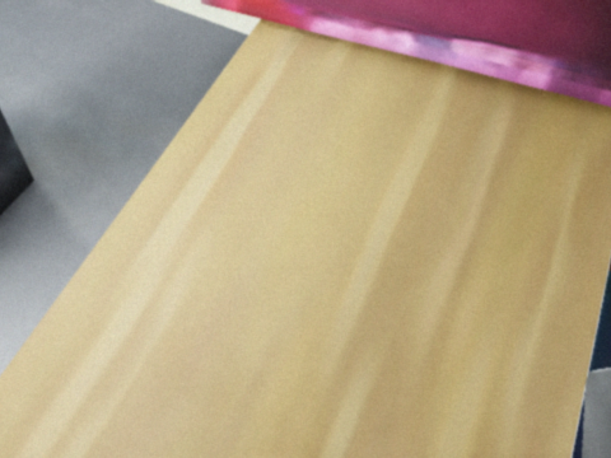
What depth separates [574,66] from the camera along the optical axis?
0.369m

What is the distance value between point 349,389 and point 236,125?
0.154 m

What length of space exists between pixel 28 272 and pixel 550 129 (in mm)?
364

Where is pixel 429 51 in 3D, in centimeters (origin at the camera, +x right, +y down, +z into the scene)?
(6.7, -9.6, 38.8)

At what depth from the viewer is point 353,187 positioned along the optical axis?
0.348 metres

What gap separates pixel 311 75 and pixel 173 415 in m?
0.201

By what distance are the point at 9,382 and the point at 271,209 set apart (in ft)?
0.448

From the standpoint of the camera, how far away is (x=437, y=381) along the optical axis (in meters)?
0.291

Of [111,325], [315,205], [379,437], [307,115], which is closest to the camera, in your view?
[379,437]

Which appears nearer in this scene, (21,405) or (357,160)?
(21,405)

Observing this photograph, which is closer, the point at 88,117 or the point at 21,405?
the point at 21,405

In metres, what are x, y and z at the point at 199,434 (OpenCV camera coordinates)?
(-0.041, 0.080, 0.276)

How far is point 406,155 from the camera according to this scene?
36.0 centimetres

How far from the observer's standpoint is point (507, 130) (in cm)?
37.1

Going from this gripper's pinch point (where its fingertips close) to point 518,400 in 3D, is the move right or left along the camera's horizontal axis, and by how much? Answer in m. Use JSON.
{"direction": "right", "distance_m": 0.098}

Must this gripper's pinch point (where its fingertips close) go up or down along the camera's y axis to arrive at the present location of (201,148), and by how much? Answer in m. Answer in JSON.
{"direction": "up", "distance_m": 0.067}

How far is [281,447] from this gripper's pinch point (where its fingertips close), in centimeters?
18.9

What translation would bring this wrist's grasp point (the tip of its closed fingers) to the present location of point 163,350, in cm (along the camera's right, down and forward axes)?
(-4.6, 2.5, 20.2)

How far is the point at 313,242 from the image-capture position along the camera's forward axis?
0.329 metres

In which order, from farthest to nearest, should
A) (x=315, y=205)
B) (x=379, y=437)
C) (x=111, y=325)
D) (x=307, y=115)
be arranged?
(x=307, y=115) > (x=315, y=205) > (x=111, y=325) > (x=379, y=437)

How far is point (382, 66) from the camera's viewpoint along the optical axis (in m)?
0.397

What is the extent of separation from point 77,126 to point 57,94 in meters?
0.044

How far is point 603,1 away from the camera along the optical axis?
39.8cm

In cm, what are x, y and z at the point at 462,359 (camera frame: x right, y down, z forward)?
(6.5, 5.4, 29.6)

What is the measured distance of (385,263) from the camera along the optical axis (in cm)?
32.3

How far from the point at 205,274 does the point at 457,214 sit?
0.398 feet

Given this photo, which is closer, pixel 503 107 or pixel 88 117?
pixel 503 107
